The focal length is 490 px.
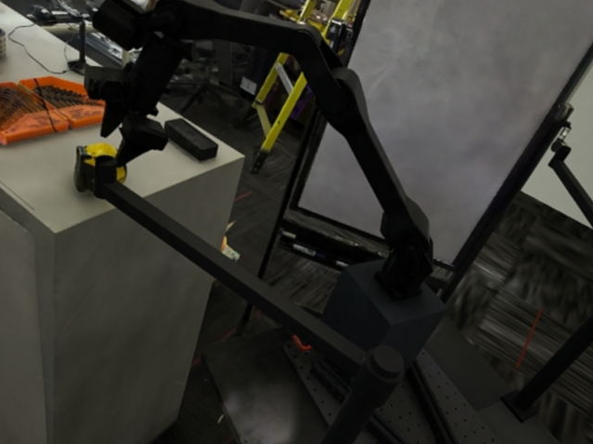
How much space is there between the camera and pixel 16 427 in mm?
1163

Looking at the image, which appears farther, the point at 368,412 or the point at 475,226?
the point at 475,226

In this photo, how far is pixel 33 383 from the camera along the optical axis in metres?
1.007

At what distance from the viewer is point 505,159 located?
4.638ft

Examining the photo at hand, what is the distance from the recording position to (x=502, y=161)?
55.87 inches

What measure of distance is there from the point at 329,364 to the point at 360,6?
91.5cm

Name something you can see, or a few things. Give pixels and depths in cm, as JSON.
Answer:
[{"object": "black duster", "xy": [179, 135], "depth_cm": 102.3}]

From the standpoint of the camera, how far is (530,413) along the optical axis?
995 mm

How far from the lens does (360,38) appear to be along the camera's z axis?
133.0 cm

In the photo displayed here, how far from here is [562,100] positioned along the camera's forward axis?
1.292 m

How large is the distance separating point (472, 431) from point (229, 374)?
18.14 inches

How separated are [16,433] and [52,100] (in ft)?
2.598

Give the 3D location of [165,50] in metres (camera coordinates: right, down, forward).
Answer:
(-0.190, -0.249, 0.717)

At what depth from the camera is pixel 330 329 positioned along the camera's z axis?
20.46 inches

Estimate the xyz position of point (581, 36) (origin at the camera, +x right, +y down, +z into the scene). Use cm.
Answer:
(69.9, -45.5, 121.1)

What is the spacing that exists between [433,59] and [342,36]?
0.249 meters

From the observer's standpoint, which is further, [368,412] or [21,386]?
[21,386]
